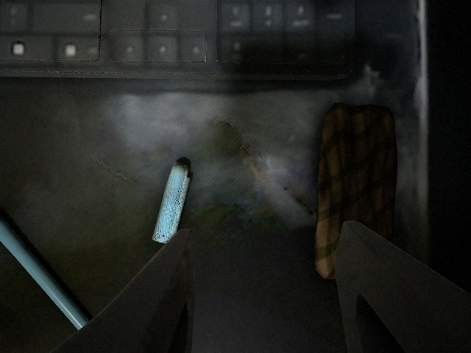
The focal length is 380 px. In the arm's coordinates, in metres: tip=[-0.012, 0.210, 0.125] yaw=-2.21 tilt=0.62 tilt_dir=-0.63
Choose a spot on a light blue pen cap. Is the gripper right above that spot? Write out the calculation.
Light blue pen cap: pixel (168, 208)
Going straight down, the gripper lands at: (248, 214)
Gap right in the picture ≈ -0.047 m
Gap up in the picture ≈ 0.005 m
Picture right, in the arm's axes = (cos(yaw), sin(yaw)) = (cos(-2.21), sin(-2.21)) = (-0.597, -0.803)
Picture up, in the arm's axes = (-sin(yaw), cos(yaw)) = (0.803, -0.597)
Move = gap right · picture right + gap up · picture up = -0.047 · (-0.597, -0.803) + 0.005 · (0.803, -0.597) = (0.032, 0.035) m
Goal = tip + move = (-0.012, 0.210) + (0.032, 0.035) = (0.020, 0.245) m
Distance to move = √(0.032² + 0.035²) = 0.047 m
Lined up (within 0.02 m)? 0.047 ≥ 0.02, so no
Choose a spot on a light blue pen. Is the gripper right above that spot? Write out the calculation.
Light blue pen: pixel (48, 285)
Going straight down, the gripper lands at: (248, 214)
Gap right in the picture ≈ -0.121 m
Gap up in the picture ≈ -0.041 m
Picture right, in the arm's axes = (cos(yaw), sin(yaw)) = (cos(-2.21), sin(-2.21)) = (-0.597, -0.803)
Picture up, in the arm's axes = (-sin(yaw), cos(yaw)) = (0.803, -0.597)
Move = gap right · picture right + gap up · picture up = -0.121 · (-0.597, -0.803) + (-0.041) · (0.803, -0.597) = (0.039, 0.122) m
Goal = tip + move = (-0.012, 0.210) + (0.039, 0.122) = (0.027, 0.332) m
Distance to move = √(0.039² + 0.122²) = 0.128 m
Lined up (within 0.02 m)? 0.128 ≥ 0.02, so no
